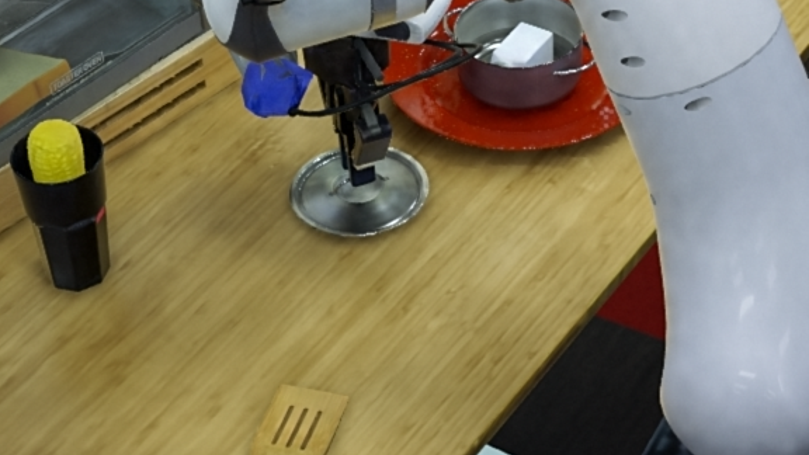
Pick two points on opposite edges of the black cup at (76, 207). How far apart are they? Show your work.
Actual size ≈ 6.5 cm
Endpoints: (28, 217), (106, 201)
Size in pixels = sqrt((106 - 28)^2 + (217 - 201)^2) = 80 px
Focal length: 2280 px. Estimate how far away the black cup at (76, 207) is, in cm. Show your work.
Depth = focal length * actual size / size in pixels = 2280 * 6.5 / 80 = 185.2 cm
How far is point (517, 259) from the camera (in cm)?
191.6
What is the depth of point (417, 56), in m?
2.112
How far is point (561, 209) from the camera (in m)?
1.960
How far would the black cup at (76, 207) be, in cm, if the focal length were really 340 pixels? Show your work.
Depth = focal length * actual size / size in pixels = 340 * 6.5 / 80 = 27.6 cm
